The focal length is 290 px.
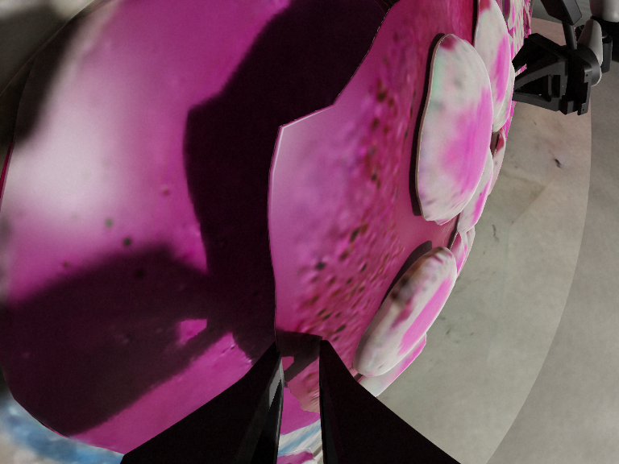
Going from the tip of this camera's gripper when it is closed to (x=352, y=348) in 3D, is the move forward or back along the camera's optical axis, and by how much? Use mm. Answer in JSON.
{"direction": "forward", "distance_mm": 20}

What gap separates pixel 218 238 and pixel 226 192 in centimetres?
1.7

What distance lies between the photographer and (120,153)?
0.217ft

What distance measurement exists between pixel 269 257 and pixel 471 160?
0.314ft

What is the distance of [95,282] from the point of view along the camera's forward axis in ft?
0.230

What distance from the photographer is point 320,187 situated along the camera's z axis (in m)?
0.066

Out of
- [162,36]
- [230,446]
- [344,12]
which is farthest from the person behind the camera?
[344,12]

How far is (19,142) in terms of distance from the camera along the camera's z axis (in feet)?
0.142

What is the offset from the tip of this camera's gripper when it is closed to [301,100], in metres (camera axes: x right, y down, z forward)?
(-0.001, -0.102, 0.011)

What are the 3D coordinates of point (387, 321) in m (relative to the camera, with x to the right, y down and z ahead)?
(0.034, 0.039, 0.122)

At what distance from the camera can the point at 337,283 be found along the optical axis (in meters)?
0.088

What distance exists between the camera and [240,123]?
0.097 meters

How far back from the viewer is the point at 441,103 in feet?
0.272

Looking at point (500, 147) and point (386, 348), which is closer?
point (386, 348)

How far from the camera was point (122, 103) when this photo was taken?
6.2cm

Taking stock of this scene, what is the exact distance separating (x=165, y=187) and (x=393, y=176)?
0.069 m

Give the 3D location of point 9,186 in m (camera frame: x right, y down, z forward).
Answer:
(-0.073, -0.011, 0.044)

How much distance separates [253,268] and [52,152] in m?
0.091

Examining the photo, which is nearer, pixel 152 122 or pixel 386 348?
pixel 152 122

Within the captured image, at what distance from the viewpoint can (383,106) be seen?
0.068 meters

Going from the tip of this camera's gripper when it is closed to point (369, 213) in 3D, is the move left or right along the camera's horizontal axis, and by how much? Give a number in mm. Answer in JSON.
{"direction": "right", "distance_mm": 20}

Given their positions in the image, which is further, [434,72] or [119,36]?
[434,72]

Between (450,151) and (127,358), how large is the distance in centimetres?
14.0

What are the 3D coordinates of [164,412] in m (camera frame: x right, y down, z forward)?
(-0.074, 0.092, 0.117)

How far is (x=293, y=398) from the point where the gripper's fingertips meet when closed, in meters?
0.146

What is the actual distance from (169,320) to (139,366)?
1.06 inches

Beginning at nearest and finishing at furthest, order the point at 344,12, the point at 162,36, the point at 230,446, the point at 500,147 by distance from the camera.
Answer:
the point at 230,446
the point at 162,36
the point at 344,12
the point at 500,147
